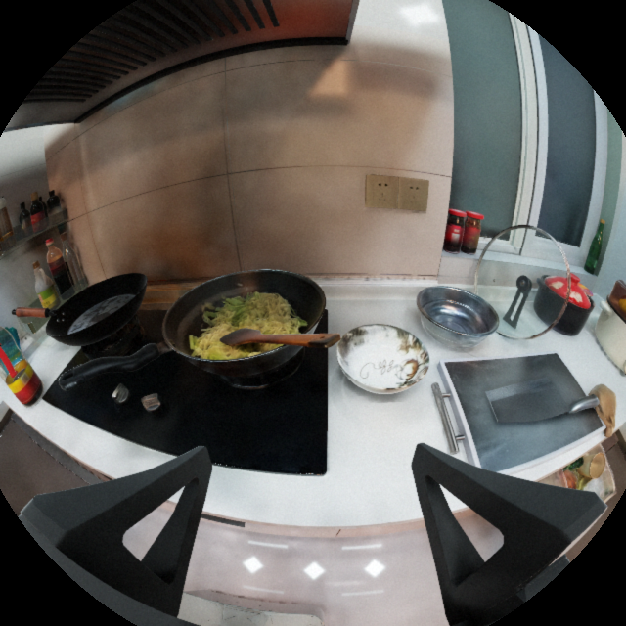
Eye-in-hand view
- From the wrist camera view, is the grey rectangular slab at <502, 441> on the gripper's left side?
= No
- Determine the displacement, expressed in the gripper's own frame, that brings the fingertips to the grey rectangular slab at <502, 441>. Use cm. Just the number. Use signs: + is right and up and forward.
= 32.1, -19.0, 17.0
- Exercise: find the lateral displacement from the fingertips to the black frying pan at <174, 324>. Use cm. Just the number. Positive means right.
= -26.9
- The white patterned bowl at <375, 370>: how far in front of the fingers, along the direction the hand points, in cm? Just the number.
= 36.7
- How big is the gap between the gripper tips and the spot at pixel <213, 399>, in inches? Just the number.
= 15.4
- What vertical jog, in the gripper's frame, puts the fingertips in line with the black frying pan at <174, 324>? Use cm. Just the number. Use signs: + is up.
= -2.4
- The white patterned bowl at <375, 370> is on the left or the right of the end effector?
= right
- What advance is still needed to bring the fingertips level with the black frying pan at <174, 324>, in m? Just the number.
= 0.344
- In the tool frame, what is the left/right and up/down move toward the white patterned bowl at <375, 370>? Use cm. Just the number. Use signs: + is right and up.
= 12.5, -12.2
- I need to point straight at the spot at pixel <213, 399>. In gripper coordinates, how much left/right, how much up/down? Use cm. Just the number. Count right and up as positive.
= -18.5, -16.0
